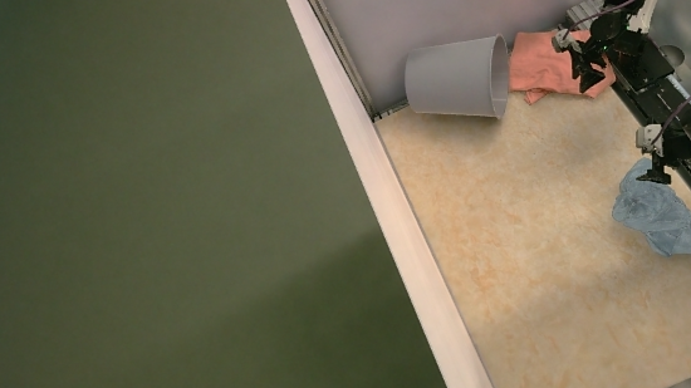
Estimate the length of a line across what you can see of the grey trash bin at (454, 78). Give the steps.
Actual span ≈ 20.8 cm
Opposite edges: (456, 42), (456, 114)
Apparent span = 114 - 42 = 72 px
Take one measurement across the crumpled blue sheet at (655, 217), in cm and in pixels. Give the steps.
Actual span ≈ 24.5 cm
Opposite edges: (624, 178), (683, 253)
Apparent span = √((683 - 624)² + (253 - 178)²) = 95 px
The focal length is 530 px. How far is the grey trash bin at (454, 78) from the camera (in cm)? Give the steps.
Distance from the camera = focal length · actual span / apparent span = 530 · 20.8 / 72 = 153.1 cm
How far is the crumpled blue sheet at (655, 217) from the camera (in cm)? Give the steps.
Distance from the camera = focal length · actual span / apparent span = 530 · 24.5 / 95 = 136.7 cm
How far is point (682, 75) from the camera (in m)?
1.582
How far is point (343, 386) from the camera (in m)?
2.244
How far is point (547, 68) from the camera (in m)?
1.674
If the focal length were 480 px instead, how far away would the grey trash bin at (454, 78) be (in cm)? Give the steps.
Distance from the camera = focal length · actual span / apparent span = 480 · 20.8 / 72 = 138.7 cm
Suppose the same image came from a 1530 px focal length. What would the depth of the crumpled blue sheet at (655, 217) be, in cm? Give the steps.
Distance from the camera = focal length · actual span / apparent span = 1530 · 24.5 / 95 = 394.6 cm
